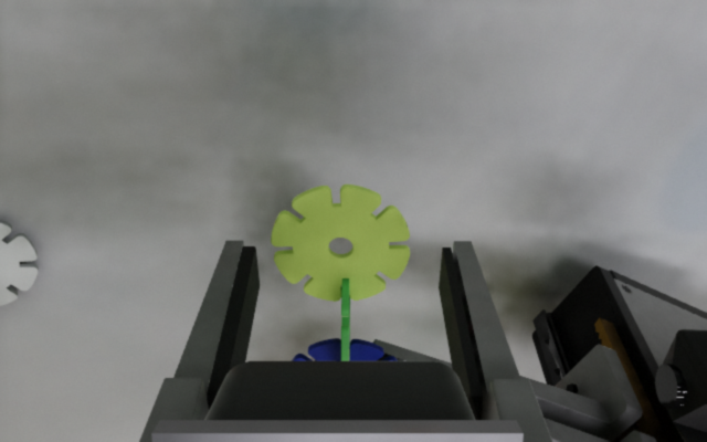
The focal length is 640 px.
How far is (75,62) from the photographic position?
0.538 ft

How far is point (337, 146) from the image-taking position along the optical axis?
0.20m

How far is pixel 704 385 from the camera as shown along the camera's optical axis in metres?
0.17

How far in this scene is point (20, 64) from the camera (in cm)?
16.0

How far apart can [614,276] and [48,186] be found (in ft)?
0.66

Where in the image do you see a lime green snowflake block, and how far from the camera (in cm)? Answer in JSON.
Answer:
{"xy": [320, 259], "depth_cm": 15.1}

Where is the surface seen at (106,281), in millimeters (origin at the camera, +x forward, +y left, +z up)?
(203, 79, -19)

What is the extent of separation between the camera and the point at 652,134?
0.798ft

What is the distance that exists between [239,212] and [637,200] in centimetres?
16.4

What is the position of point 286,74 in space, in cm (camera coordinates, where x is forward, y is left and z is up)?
(18.4, 1.9, 4.2)

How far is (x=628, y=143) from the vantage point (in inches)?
9.51

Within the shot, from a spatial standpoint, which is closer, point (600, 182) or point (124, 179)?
point (124, 179)

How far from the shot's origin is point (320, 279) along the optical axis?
0.505 ft

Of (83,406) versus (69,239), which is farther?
(83,406)

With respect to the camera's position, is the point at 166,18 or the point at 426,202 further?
the point at 426,202

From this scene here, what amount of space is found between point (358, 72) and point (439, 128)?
36mm

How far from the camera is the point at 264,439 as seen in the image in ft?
0.15

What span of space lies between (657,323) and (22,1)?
0.742ft
